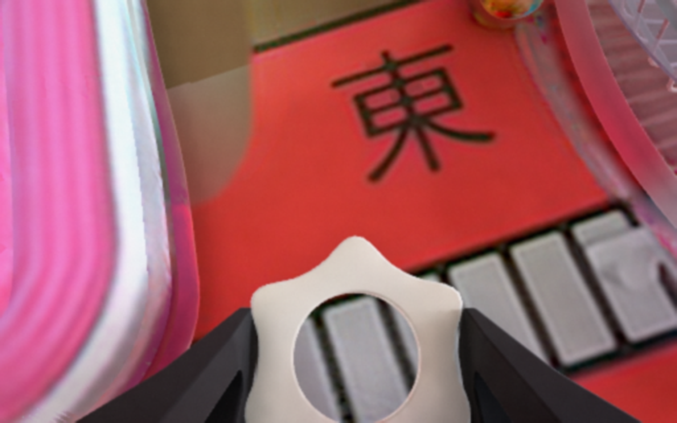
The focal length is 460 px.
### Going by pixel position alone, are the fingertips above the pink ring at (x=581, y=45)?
No.

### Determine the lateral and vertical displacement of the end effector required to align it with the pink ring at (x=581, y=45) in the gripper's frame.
7.9 centimetres right and 5.4 centimetres up, roughly.

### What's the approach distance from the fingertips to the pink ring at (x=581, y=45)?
It's 8.8 centimetres.

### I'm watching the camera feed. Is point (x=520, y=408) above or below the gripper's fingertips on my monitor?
In the frame, point (x=520, y=408) is below the gripper's fingertips.

